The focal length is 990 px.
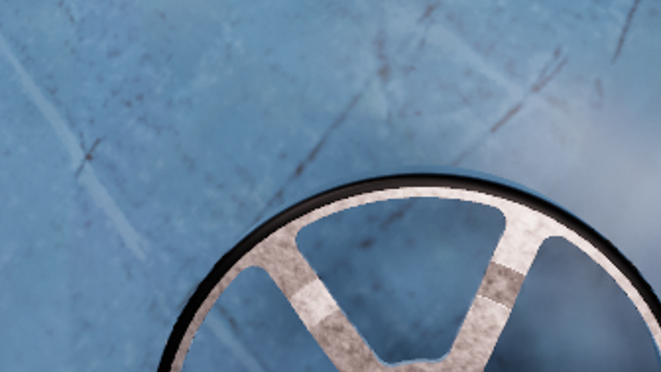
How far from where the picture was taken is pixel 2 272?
0.21 m

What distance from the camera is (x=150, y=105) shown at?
0.21 metres

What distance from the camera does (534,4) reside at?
0.18 metres

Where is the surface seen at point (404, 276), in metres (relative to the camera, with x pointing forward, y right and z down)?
(0.186, 0.014, 0.017)

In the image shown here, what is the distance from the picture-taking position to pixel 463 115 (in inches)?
7.34

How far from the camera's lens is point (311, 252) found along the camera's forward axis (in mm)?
193

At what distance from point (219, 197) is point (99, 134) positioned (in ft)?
0.10

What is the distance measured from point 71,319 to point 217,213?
3.8 cm

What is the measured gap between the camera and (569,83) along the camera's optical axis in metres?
0.18

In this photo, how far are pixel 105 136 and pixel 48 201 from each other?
1.9 cm

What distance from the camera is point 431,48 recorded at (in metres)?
0.19

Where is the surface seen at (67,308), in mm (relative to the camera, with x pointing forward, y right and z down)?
(208, -54, 25)

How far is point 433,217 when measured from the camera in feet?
0.61

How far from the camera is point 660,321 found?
149mm

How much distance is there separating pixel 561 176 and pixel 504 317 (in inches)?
1.59

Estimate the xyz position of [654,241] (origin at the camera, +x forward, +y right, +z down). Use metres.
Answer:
(0.173, 0.058, 0.010)

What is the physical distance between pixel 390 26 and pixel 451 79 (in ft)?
0.05
